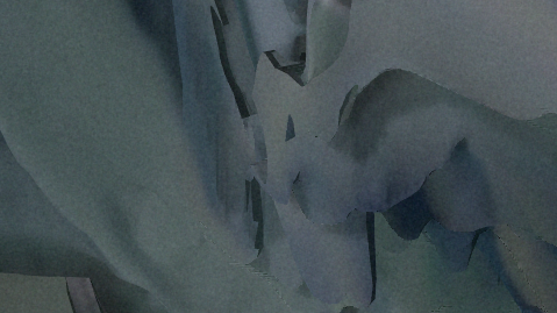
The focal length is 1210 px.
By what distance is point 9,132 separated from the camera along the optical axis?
1.211 ft

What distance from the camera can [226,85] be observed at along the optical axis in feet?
1.065

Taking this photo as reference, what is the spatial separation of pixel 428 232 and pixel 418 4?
2.73 inches

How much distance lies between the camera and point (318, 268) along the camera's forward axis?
285 millimetres

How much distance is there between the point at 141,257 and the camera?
36.9cm

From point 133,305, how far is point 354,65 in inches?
6.17

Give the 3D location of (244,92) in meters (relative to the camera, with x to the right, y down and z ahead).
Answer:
(-0.009, -0.017, 0.319)

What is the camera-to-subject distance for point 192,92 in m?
0.324

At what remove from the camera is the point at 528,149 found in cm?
28.1

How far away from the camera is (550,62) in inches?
9.60

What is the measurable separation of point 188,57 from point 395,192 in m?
0.080

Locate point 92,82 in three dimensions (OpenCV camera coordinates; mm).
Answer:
(-54, -22, 349)

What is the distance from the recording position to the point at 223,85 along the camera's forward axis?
326 mm
